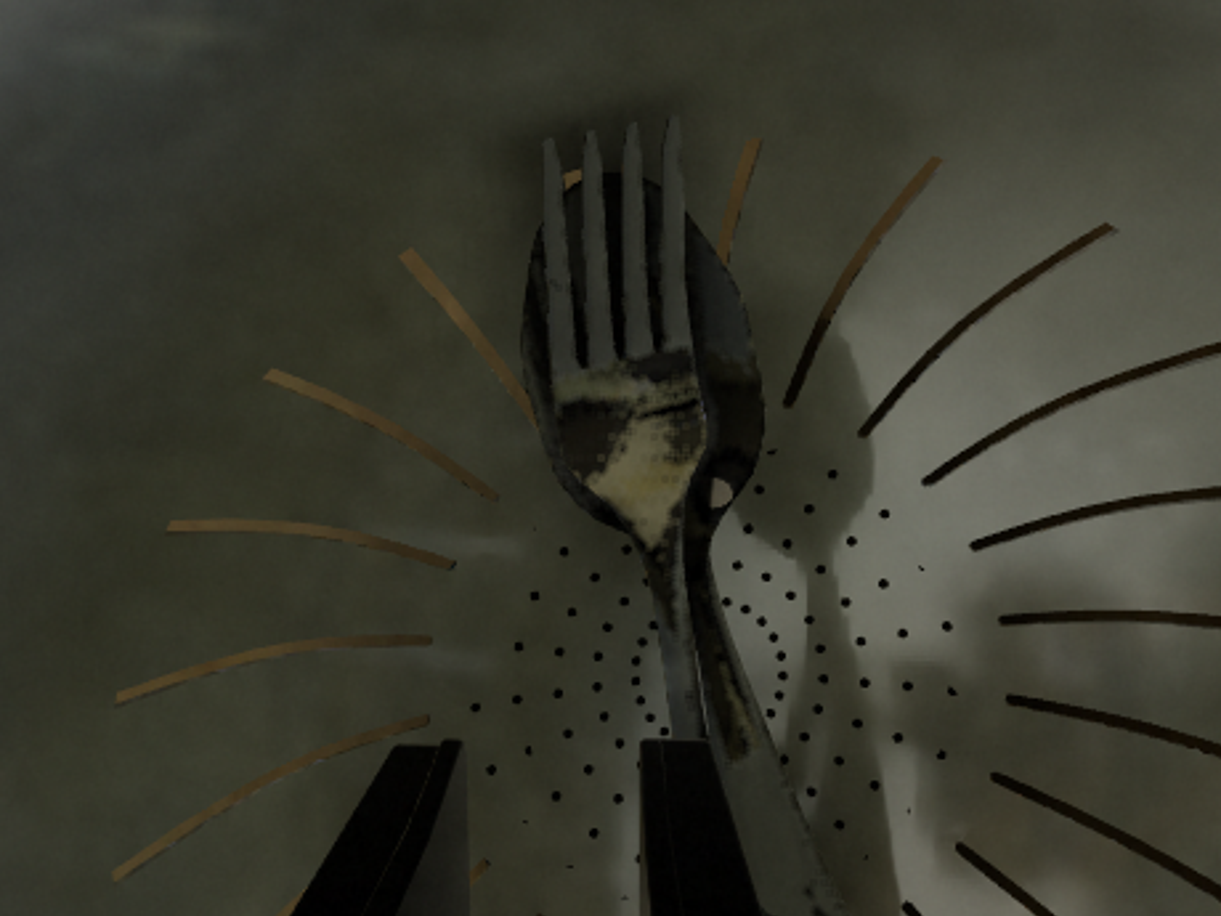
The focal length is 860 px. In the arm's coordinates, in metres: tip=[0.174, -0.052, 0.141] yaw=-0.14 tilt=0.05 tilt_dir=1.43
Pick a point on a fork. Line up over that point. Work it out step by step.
Fork: at (648, 465)
Where the gripper would land: (583, 604)
Gap right in the picture ≈ 0.012 m
Gap up in the picture ≈ 0.035 m
Picture right, in the arm's axes = (cos(yaw), sin(yaw)) = (cos(-0.14), sin(-0.14)) = (0.990, -0.140)
Picture up, in the arm's axes = (-sin(yaw), cos(yaw)) = (0.140, 0.990)
Move = gap right * picture right + gap up * picture up = 0.012 * (0.990, -0.140) + 0.035 * (0.140, 0.990) = (0.017, 0.033) m
Target = tip + move = (0.174, -0.052) + (0.017, 0.033) = (0.191, -0.019) m
Distance to move = sqrt(0.017^2 + 0.033^2) = 0.037 m
Already lined up (within 0.02 m)? 0.037 >= 0.02, so no
